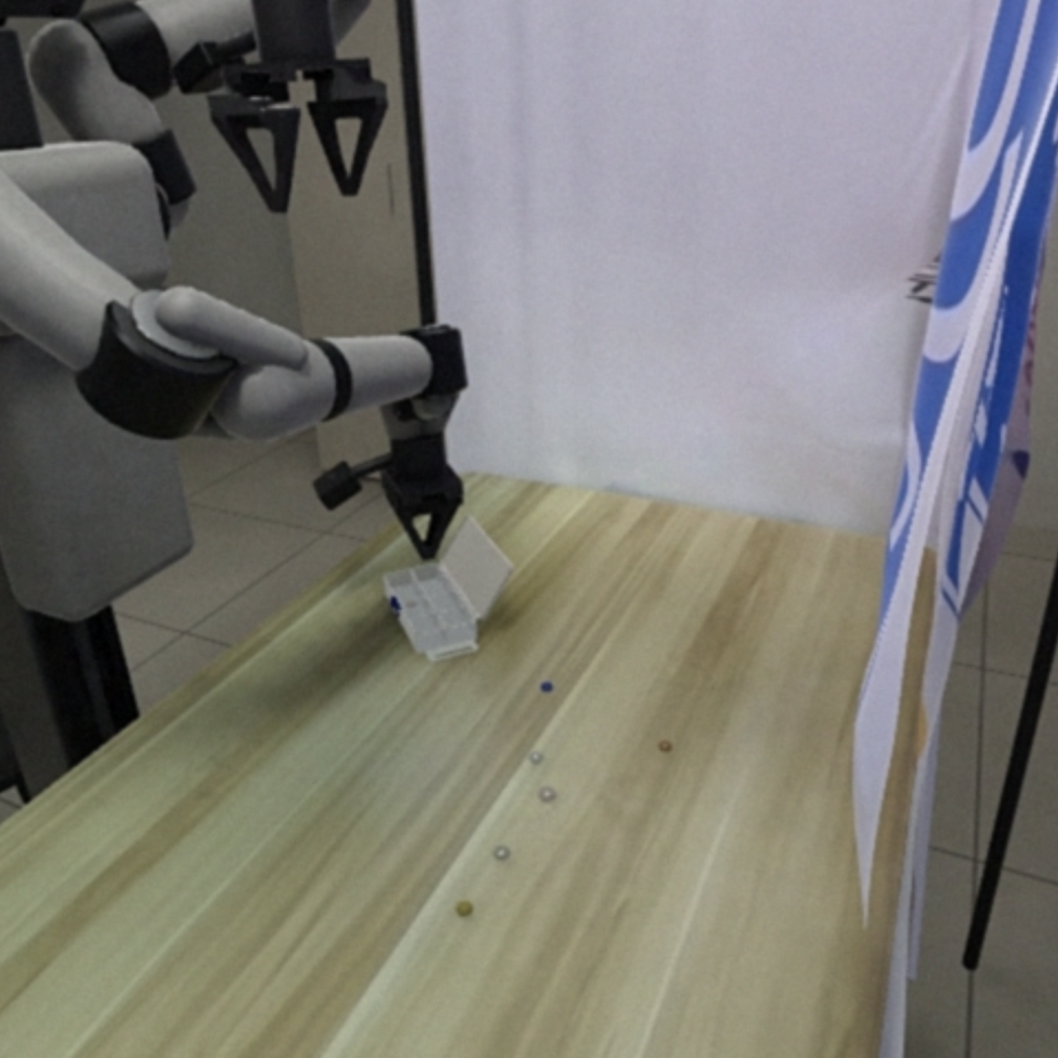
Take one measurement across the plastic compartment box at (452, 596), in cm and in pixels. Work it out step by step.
Real size ≈ 12.5 cm
Edge pixels: (405, 631), (505, 558)
Apparent size = √((505 - 405)² + (631 - 558)²) = 124 px
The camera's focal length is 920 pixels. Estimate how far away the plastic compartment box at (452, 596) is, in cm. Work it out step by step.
Depth = focal length · real size / apparent size = 920 · 12.5 / 124 = 92.7 cm
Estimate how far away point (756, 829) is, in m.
0.682
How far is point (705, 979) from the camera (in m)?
0.572
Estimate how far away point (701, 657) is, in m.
0.882
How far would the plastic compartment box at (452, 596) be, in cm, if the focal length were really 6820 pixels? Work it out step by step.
Depth = focal length · real size / apparent size = 6820 · 12.5 / 124 = 687.5 cm
